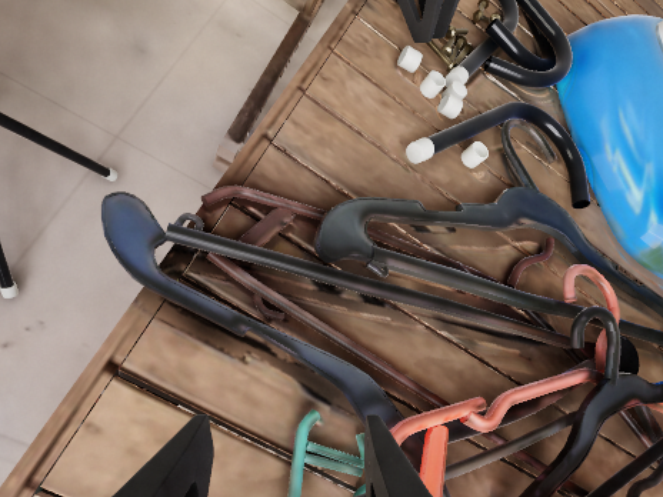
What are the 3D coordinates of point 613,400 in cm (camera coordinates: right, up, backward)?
(16.8, -9.1, -25.7)

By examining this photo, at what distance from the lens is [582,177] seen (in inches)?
14.48

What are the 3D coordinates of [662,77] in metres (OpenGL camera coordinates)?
(0.282, 0.144, -0.392)

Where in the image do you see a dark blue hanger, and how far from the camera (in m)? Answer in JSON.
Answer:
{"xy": [133, 240], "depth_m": 0.192}

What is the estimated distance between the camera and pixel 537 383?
240 mm

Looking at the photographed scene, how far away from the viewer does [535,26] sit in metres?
0.44

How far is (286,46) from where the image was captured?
709 mm

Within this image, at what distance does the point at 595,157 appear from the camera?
1.258 feet

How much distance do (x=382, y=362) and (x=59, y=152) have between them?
436 millimetres

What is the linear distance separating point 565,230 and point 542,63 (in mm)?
161

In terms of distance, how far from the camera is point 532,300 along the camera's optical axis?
0.28m

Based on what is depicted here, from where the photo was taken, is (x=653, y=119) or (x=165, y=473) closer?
(x=165, y=473)

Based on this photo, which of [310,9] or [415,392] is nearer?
[415,392]

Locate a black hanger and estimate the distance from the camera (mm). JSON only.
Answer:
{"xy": [626, 392], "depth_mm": 262}

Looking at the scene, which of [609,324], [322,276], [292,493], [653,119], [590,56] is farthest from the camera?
[590,56]

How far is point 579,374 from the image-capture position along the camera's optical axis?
257mm

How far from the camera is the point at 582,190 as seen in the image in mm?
362

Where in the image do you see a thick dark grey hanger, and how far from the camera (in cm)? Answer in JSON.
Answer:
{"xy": [349, 232], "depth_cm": 23.3}

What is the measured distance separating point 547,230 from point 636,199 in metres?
0.10
